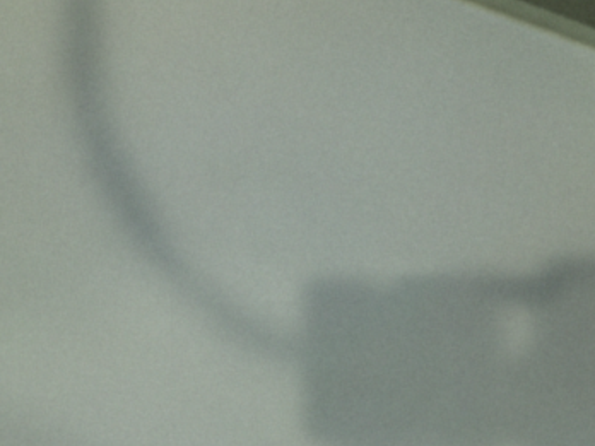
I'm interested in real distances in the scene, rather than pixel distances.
The distance of the spot at (467, 375) from the spot at (537, 134) is about 4.1 cm.
The spot at (14, 294) has a depth from the camera of 24.0 cm.
The spot at (484, 214) appears at a camera distance of 23.4 cm.
Relative to the camera, the spot at (428, 26) sits at a depth of 22.7 cm.
The spot at (537, 134) has a depth from the camera of 23.1 cm.
From the spot at (334, 316) to the spot at (428, 26) it is 4.9 cm.
